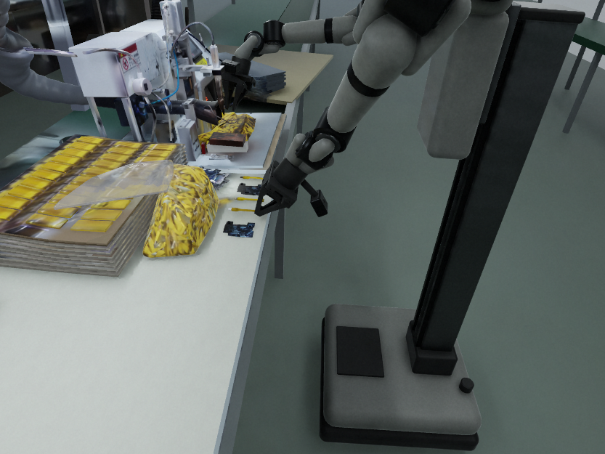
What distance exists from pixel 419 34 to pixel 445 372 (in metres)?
1.10

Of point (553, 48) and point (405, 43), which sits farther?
point (553, 48)

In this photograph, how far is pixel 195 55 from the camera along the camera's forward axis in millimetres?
1195

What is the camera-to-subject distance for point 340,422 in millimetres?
1211

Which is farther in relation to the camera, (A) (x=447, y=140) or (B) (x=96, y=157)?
(B) (x=96, y=157)

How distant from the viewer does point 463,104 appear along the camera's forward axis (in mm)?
827

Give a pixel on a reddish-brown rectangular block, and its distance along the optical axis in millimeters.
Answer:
(213, 140), 1099 millimeters

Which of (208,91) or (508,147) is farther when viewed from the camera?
(208,91)

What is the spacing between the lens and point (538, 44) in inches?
31.09

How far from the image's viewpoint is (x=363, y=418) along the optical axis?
1.20 metres

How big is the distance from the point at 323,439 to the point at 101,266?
2.910 feet

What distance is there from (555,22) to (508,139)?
22.8 centimetres

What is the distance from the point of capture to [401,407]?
1.22 m

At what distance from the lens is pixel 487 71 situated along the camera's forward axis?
790mm

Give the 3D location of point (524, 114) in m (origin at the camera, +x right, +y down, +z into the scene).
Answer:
(0.459, -0.233, 0.864)

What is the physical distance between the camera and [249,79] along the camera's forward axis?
1227 millimetres

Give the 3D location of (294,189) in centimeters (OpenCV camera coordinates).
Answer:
(-1.6, -7.5, 83.9)

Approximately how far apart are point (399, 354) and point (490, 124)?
2.660 feet
